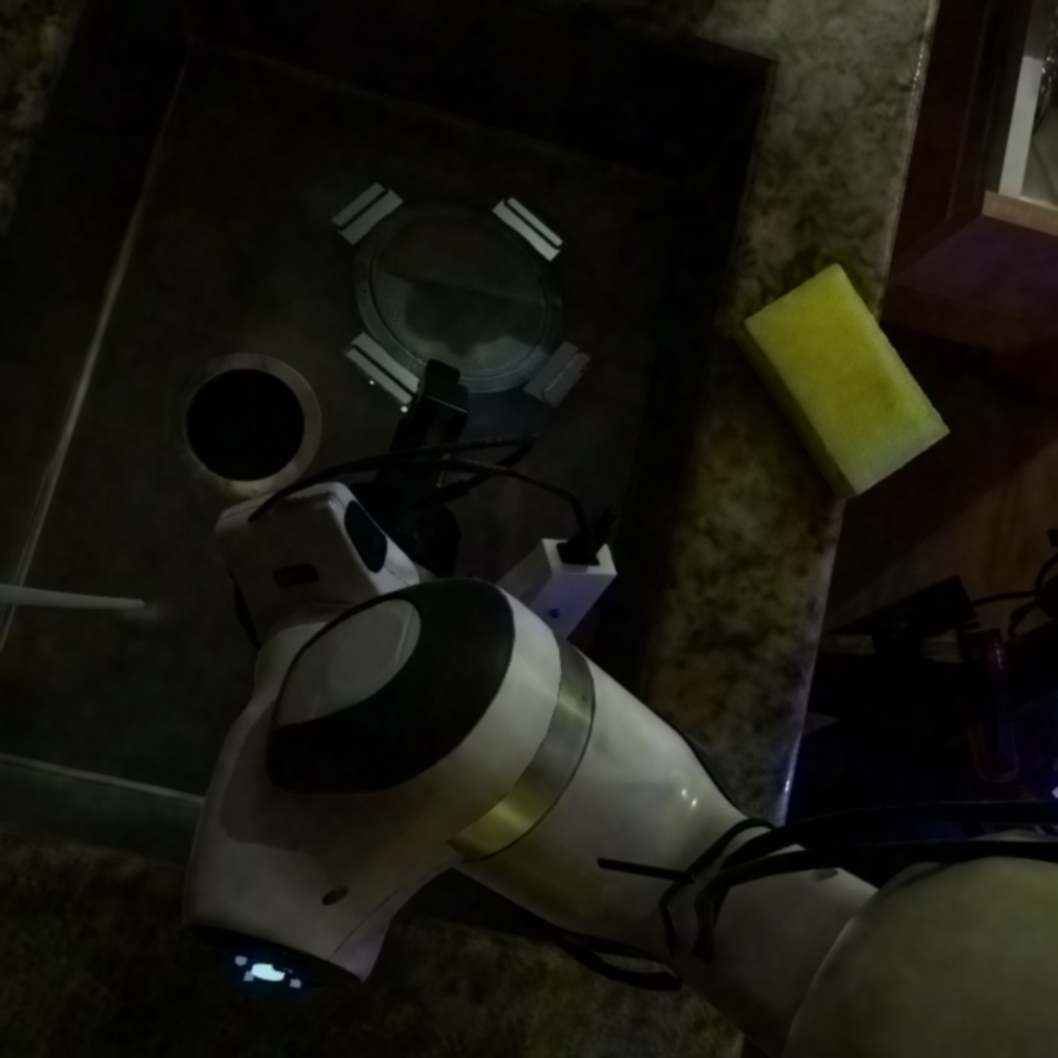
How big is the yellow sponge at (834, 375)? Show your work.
Actual size ≈ 11.4 cm
Opposite edges: (781, 296), (897, 469)
Size in the image = sqrt((897 - 781)^2 + (469 - 296)^2) = 208 px
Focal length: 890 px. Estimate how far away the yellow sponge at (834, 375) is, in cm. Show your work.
Depth = focal length * actual size / size in the image = 890 * 11.4 / 208 = 48.8 cm
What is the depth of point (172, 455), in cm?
61.9
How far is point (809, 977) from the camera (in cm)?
26.3
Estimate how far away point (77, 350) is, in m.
0.600
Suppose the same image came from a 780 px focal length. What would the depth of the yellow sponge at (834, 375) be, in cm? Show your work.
Depth = focal length * actual size / size in the image = 780 * 11.4 / 208 = 42.8 cm
